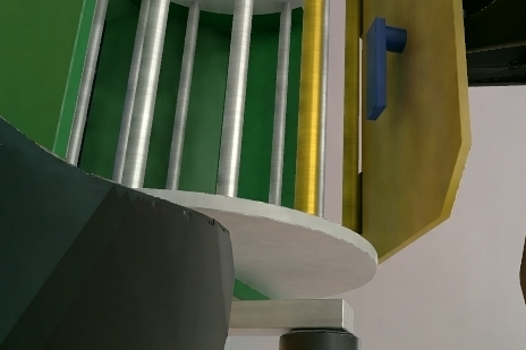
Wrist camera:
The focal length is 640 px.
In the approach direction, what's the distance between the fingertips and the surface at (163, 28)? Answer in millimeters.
About 69 millimetres.
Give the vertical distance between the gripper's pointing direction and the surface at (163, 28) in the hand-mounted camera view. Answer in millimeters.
11 millimetres up.
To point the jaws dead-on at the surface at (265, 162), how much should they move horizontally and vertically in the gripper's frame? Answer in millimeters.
35 millimetres left, 87 millimetres down.
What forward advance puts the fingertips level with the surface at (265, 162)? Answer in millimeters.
About 165 millimetres.
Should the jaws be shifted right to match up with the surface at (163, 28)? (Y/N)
N.
